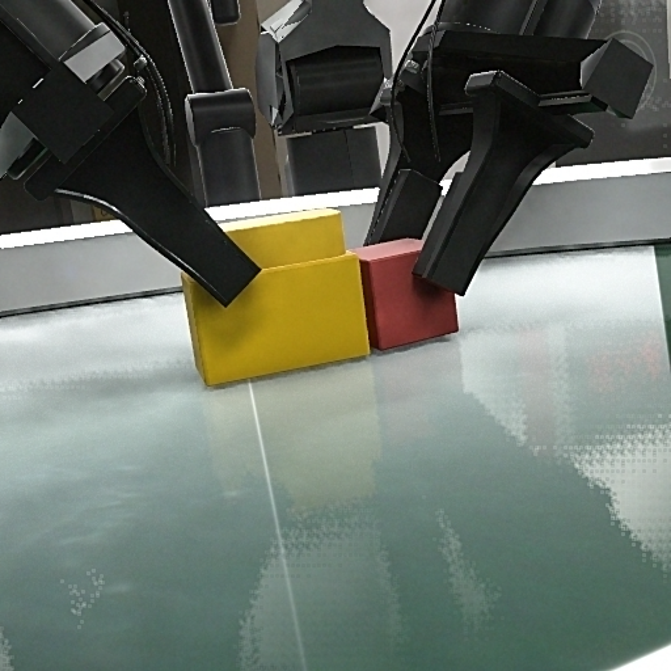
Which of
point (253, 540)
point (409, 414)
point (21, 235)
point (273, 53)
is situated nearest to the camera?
point (253, 540)

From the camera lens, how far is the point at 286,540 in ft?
0.703

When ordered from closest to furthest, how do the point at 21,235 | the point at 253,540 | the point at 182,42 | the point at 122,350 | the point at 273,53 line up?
the point at 253,540 < the point at 122,350 < the point at 21,235 < the point at 273,53 < the point at 182,42

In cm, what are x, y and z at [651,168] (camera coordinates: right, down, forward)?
(17.3, -9.1, 51.2)

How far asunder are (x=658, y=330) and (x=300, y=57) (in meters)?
0.429

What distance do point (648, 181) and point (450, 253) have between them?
0.649 feet

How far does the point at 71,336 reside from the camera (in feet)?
1.527

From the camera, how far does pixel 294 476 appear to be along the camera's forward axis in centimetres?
25.1

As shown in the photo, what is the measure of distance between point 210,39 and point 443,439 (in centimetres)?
106.6

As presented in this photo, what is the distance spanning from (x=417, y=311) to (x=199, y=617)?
0.196m

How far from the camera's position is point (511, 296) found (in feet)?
1.406

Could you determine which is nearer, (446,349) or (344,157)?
(446,349)

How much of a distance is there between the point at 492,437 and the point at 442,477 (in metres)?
0.030

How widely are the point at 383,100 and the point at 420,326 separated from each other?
0.350ft

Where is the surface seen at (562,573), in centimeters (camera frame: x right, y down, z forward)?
(4.5, 4.7, 18.5)

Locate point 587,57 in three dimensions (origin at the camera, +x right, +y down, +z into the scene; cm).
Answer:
(8.3, -9.1, 30.7)

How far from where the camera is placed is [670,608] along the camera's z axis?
0.168 meters

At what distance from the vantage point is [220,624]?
182mm

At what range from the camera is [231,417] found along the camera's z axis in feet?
1.008

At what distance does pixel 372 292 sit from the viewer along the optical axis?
352 mm

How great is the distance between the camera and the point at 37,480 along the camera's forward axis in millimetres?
273

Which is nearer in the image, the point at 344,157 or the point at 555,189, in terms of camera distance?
the point at 555,189

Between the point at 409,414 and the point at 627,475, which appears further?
the point at 409,414
